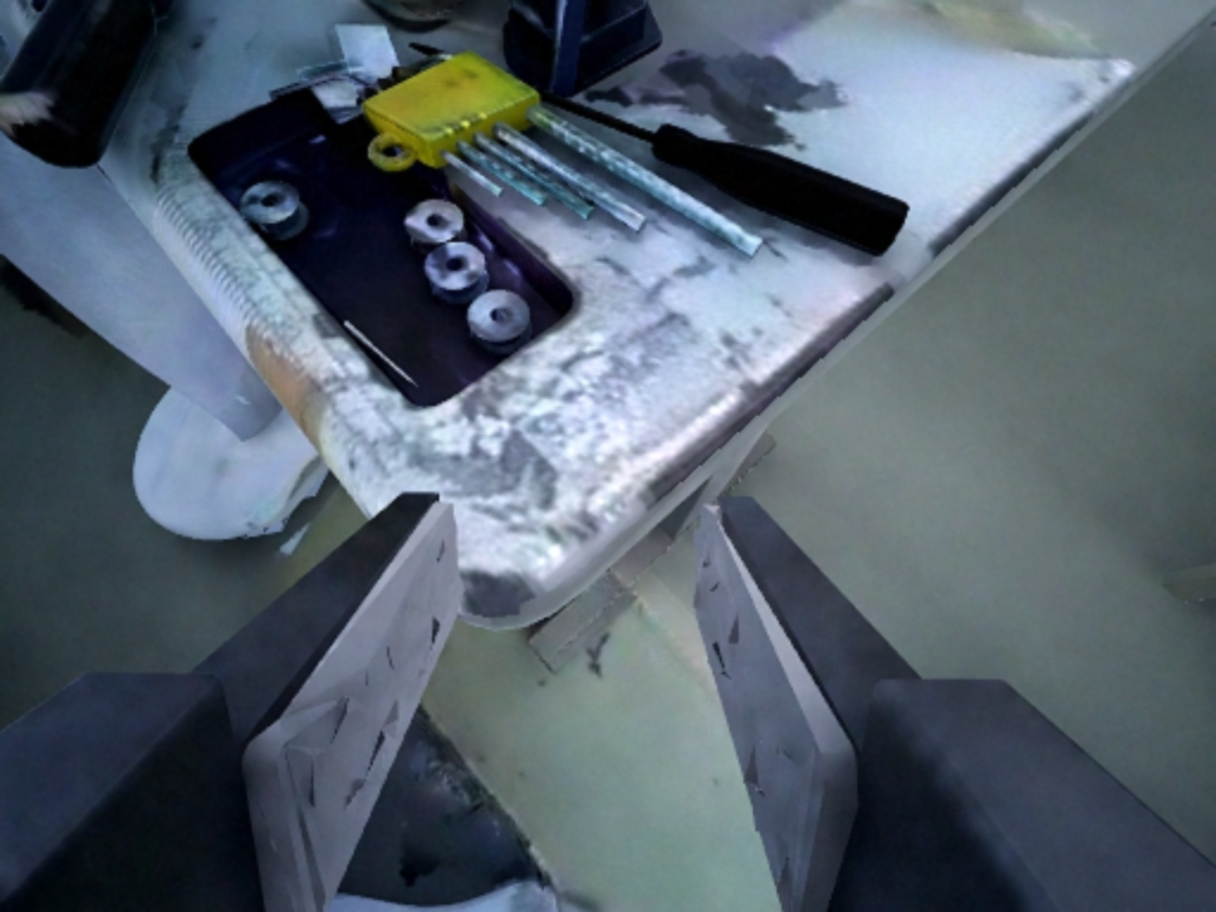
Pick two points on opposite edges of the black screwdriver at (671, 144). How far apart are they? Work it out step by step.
Real span ≈ 14.5 cm
Endpoints: (539, 94), (899, 232)
Span in the image = √((899 − 539)² + (232 − 94)²) = 386 px
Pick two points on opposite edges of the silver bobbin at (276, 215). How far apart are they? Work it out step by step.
Real span ≈ 2.2 cm
Endpoints: (259, 184), (288, 236)
Span in the image = √((288 − 259)² + (236 − 184)²) = 60 px
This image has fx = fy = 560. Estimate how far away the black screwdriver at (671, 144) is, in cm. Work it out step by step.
Depth = focal length × real span ÷ span in the image = 560 × 14.5 ÷ 386 = 21.0 cm
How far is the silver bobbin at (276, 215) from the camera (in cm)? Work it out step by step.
Depth = focal length × real span ÷ span in the image = 560 × 2.2 ÷ 60 = 20.5 cm
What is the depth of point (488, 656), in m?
0.890
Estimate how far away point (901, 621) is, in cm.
94.2
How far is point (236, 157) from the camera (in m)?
0.230
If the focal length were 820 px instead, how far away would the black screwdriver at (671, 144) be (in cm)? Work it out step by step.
Depth = focal length × real span ÷ span in the image = 820 × 14.5 ÷ 386 = 30.8 cm
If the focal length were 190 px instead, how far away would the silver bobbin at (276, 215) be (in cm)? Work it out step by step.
Depth = focal length × real span ÷ span in the image = 190 × 2.2 ÷ 60 = 7.0 cm
